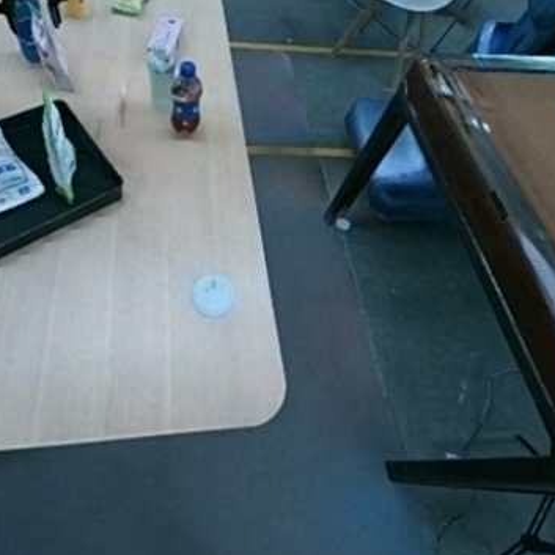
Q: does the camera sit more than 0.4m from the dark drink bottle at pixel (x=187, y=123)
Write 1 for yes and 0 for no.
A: 1
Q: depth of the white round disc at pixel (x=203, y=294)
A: approximately 0.639m
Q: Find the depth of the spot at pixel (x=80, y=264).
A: approximately 0.609m
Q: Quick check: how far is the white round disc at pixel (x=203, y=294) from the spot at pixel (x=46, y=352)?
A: approximately 0.254m
